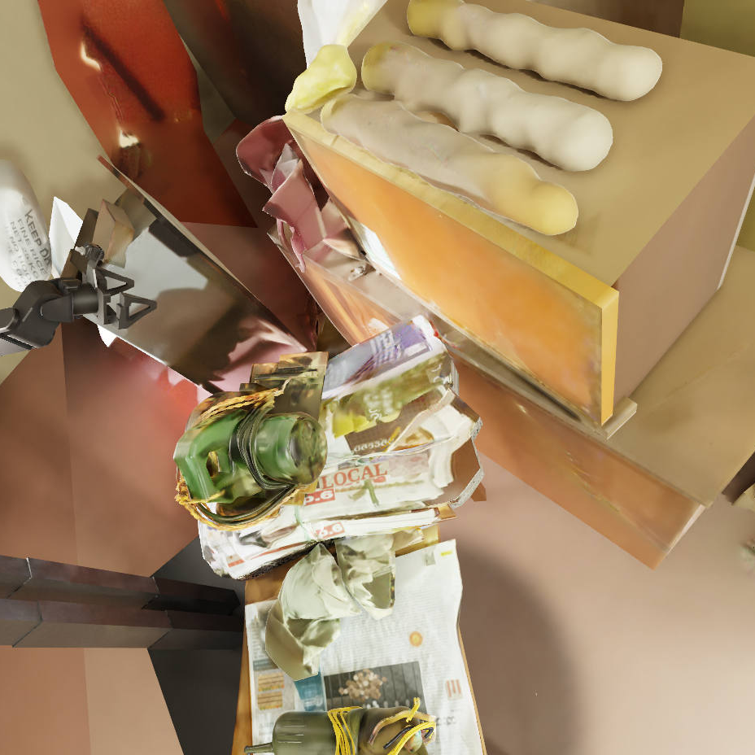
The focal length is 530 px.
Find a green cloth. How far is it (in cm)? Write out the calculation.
Location: (372, 568)
Opposite edges: (266, 651), (416, 528)
Apparent size = sqrt((416 - 266)**2 + (651 - 528)**2) = 194 px
True size ~ 34.0 cm
Depth = focal length * true size / apparent size = 530 * 34.0 / 194 = 92.9 cm
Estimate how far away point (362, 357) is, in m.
1.042
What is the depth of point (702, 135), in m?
0.529
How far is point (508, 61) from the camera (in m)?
0.651
